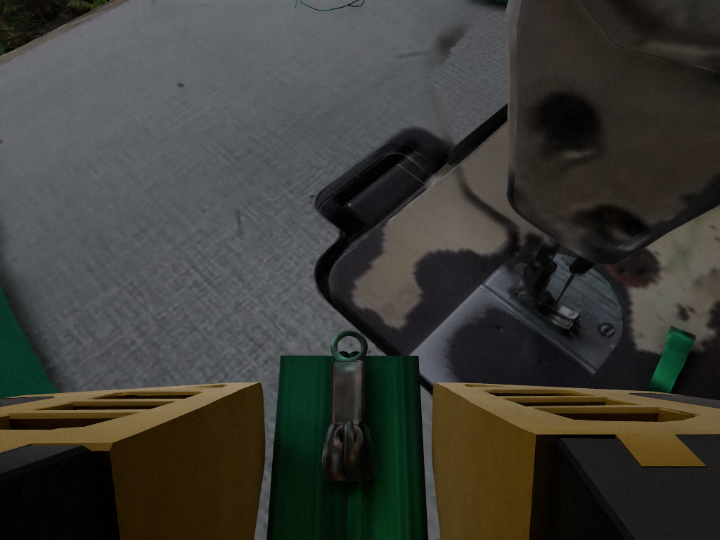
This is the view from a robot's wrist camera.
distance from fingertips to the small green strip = 205 mm.
